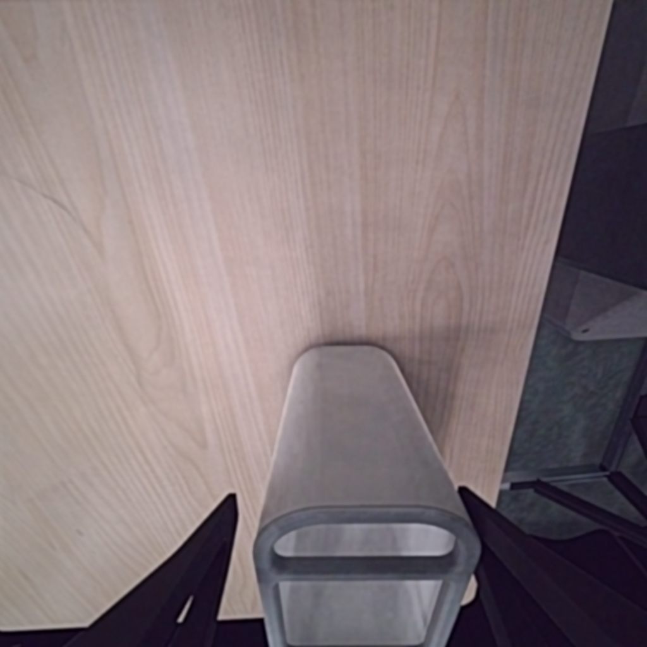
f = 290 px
The image puts the point at (456, 255) at a depth of 169 mm.
Measured in 3D, the distance from the point at (146, 408) to the toothbrush holder near (338, 456) is 175 mm.
In camera coordinates, the toothbrush holder near (338, 456) has a depth of 108 mm.
Between the point at (50, 508) and the point at (146, 408), the lens is nearest to the point at (146, 408).
From where the picture was taken, the point at (284, 90) is about 136 mm away.
Given the point at (4, 505) and the point at (76, 35), the farther one from the lens is the point at (4, 505).
